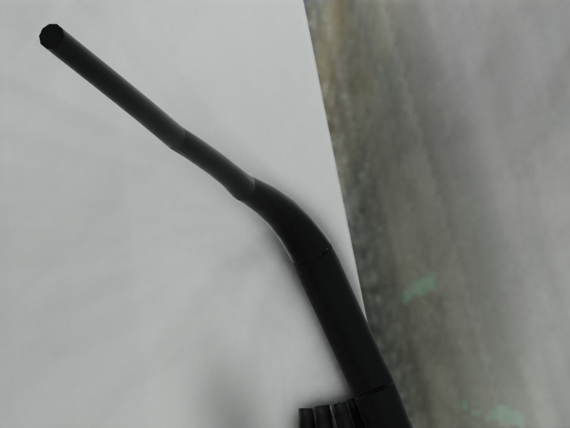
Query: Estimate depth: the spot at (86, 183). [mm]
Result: 192
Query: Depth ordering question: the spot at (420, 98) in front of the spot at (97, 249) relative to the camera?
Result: No.
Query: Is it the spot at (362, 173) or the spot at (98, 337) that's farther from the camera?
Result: spot at (362, 173)
